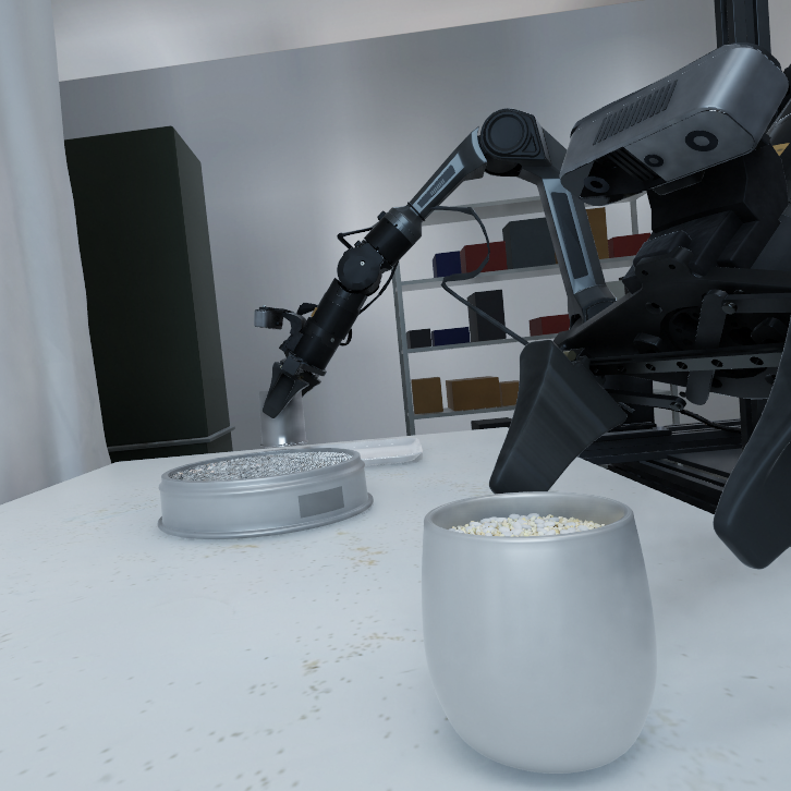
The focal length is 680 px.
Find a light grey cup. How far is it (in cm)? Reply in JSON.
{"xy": [579, 658], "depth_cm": 19.5}
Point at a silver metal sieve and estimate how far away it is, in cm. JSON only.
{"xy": [259, 507], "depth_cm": 56.3}
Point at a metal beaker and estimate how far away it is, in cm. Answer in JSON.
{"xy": [282, 427], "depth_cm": 95.5}
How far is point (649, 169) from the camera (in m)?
0.246
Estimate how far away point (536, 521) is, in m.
0.249
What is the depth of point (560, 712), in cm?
19.7
